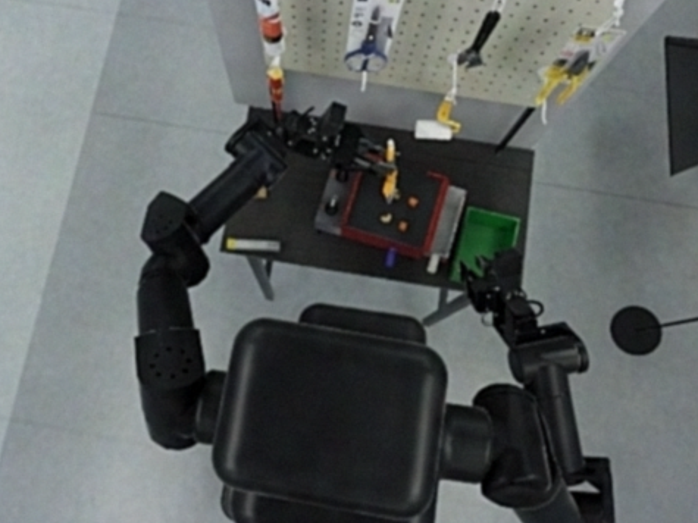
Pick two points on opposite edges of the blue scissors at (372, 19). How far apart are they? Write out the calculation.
True size ≈ 7.9 cm
Edges: (351, 14), (396, 25)
Size in pixels = √((396 - 351)² + (25 - 14)²) = 46 px
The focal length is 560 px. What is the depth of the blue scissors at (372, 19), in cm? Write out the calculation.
Depth = focal length · true size / size in pixels = 560 · 7.9 / 46 = 96.2 cm
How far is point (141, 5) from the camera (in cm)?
252.4
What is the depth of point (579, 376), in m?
2.197
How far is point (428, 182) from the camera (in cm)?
130.6
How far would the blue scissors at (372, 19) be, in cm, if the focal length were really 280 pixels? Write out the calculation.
Depth = focal length · true size / size in pixels = 280 · 7.9 / 46 = 48.1 cm
